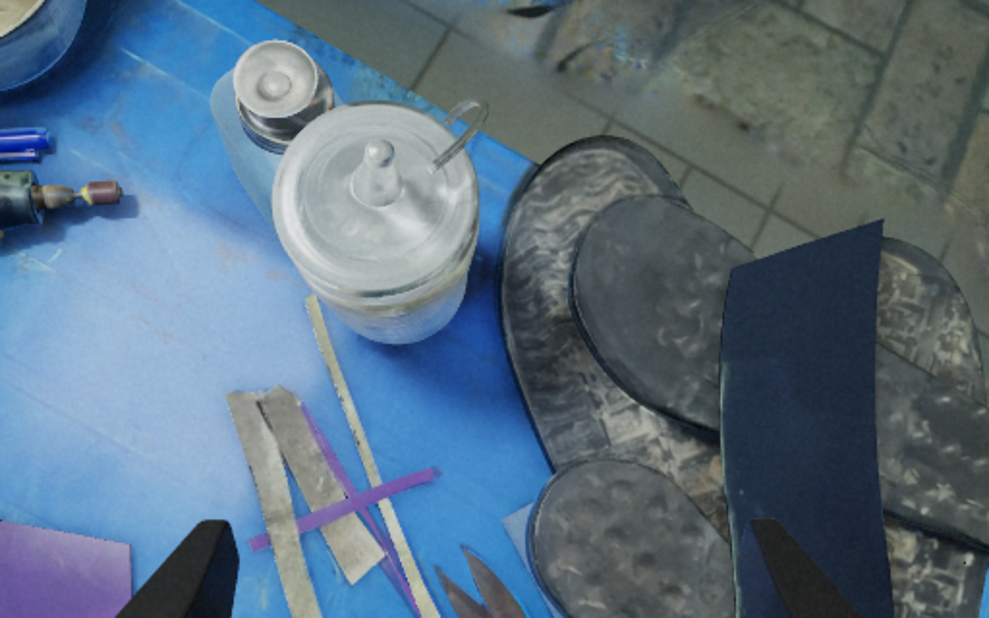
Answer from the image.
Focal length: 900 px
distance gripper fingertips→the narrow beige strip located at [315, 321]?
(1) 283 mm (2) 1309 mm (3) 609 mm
(1) 283 mm
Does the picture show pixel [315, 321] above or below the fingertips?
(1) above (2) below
(1) above
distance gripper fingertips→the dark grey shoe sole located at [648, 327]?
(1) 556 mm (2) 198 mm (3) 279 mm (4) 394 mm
(3) 279 mm
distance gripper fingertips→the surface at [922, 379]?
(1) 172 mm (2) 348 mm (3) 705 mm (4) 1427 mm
(2) 348 mm
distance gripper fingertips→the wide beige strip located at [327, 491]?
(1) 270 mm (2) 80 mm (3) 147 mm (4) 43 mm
(1) 270 mm
